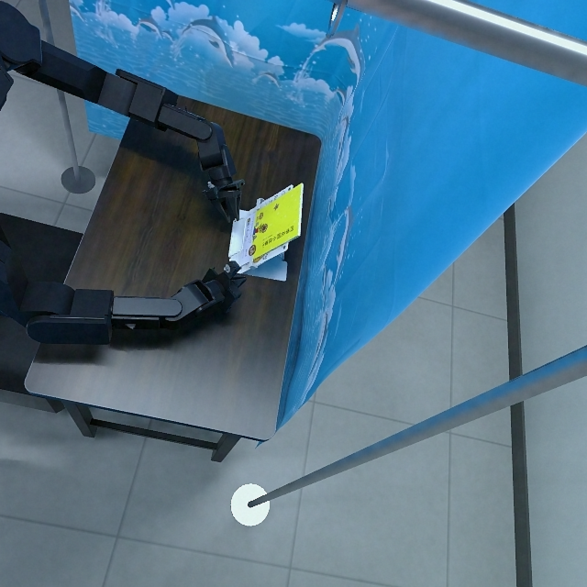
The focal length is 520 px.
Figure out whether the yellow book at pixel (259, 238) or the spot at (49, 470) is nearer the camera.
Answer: The yellow book at pixel (259, 238).
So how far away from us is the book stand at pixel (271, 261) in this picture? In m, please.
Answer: Approx. 1.48 m.
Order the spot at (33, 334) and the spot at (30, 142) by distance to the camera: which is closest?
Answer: The spot at (33, 334).
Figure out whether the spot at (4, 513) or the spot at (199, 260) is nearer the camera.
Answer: The spot at (199, 260).
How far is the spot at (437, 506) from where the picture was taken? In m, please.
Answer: Approx. 2.05 m.
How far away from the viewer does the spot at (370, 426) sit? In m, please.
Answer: Approx. 2.13 m.
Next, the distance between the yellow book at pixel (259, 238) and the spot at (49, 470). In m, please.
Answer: Approx. 1.12 m.
